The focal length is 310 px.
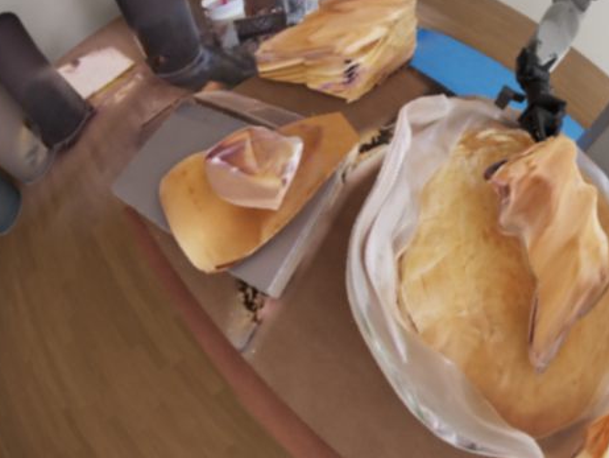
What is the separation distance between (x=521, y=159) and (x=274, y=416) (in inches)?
23.04

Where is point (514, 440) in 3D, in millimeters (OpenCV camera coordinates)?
(264, 273, 258)

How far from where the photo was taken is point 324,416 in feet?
1.316

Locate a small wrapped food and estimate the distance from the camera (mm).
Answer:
(255, 155), 408 mm

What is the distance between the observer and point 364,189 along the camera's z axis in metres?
0.540

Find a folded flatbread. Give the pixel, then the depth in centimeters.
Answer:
(563,280), 36.1 centimeters

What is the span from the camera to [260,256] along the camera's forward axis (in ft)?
1.325

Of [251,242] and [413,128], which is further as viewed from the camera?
[413,128]

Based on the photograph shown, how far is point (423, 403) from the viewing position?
285 millimetres

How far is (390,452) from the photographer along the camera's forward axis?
370mm

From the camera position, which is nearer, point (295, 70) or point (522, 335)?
point (522, 335)

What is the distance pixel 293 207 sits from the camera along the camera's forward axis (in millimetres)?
383

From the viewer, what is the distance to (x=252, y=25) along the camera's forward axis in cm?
156.3

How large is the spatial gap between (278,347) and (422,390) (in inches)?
8.94

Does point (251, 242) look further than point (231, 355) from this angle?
No

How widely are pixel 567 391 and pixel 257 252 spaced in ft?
1.883

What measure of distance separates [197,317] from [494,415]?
505mm

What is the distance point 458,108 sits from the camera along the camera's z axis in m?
0.509

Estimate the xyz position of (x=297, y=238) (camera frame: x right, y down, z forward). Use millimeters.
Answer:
(-10, 12, 412)
